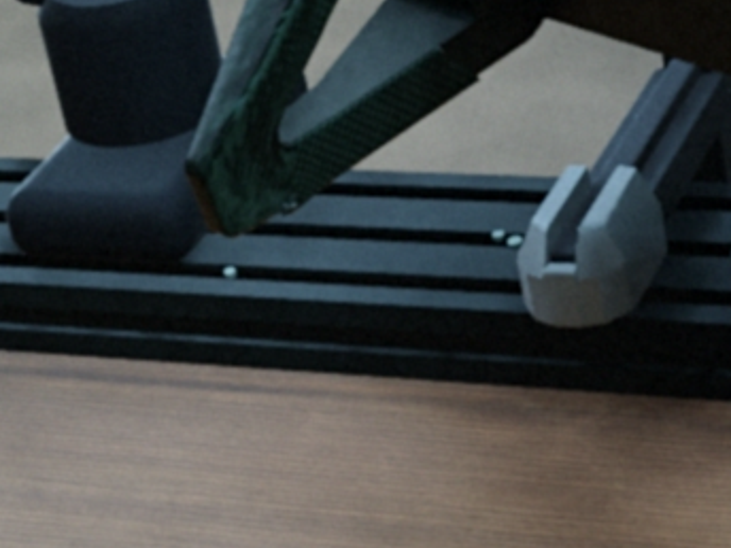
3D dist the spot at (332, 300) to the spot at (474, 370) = 36 mm.
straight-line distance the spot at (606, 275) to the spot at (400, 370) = 61 mm.
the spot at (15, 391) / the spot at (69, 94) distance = 74 mm.
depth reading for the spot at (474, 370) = 651 mm.
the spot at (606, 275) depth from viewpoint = 621 mm.
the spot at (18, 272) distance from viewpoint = 695 mm.
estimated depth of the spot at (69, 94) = 703 mm.
